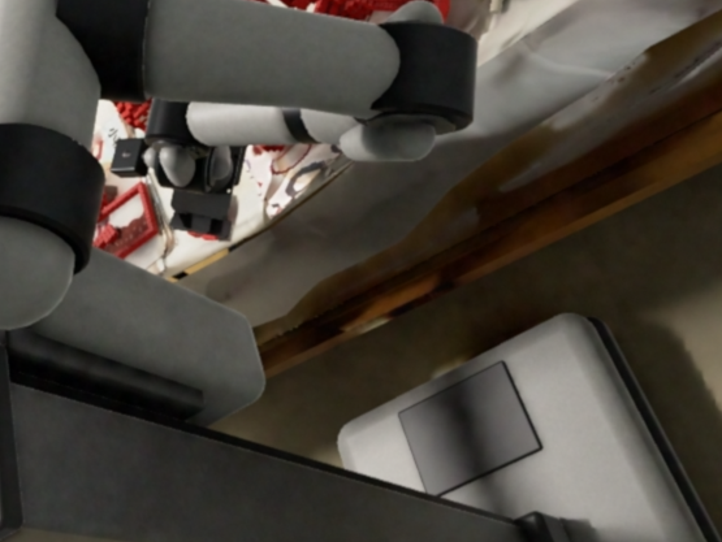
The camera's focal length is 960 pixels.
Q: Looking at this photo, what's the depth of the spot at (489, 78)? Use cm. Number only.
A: 111.7
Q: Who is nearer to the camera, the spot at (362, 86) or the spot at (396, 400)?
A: spot at (362, 86)
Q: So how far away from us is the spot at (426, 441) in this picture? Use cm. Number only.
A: 158.0
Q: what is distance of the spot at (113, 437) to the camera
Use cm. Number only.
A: 69.6
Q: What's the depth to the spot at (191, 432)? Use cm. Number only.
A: 80.6
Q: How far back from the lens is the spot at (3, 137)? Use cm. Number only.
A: 53.7
